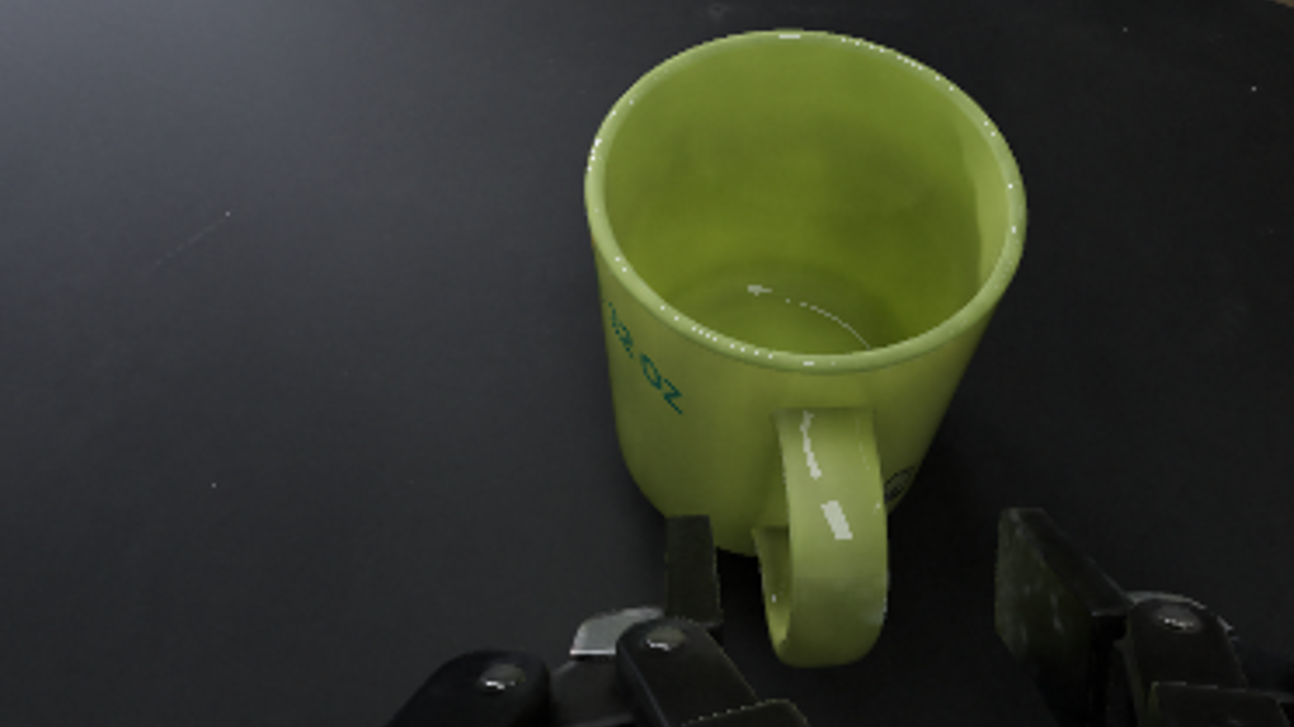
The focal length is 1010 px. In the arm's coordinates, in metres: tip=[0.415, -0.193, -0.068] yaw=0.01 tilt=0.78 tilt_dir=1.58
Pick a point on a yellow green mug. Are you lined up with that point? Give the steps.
Yellow green mug: pixel (721, 262)
Going straight down, the gripper lands at: (848, 572)
Error right in the picture ≈ -0.014 m
Error up in the picture ≈ 0.108 m
Picture right, in the arm's axes = (cos(yaw), sin(yaw)) = (cos(0.01), sin(0.01)) = (1.000, 0.010)
Picture up, in the arm's axes = (-sin(yaw), cos(yaw)) = (-0.010, 1.000)
Move = error right * picture right + error up * picture up = -0.014 * (1.000, 0.010) + 0.108 * (-0.010, 1.000) = (-0.015, 0.108) m
Target = tip + move = (0.415, -0.193) + (-0.015, 0.108) = (0.400, -0.085) m
Distance to move = sqrt((-0.015)^2 + 0.108^2) = 0.109 m
Lined up (within 0.02 m)? 0.109 >= 0.02, so no
